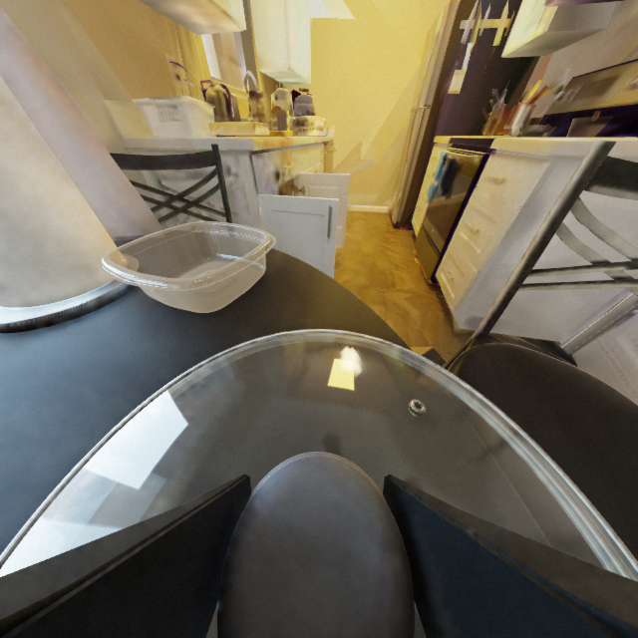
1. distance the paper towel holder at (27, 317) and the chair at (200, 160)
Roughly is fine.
87 centimetres
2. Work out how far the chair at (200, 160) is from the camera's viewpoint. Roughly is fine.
78 centimetres
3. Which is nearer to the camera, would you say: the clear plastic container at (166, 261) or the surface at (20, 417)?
the surface at (20, 417)
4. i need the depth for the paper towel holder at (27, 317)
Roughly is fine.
21 centimetres
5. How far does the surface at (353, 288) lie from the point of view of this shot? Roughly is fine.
159 centimetres
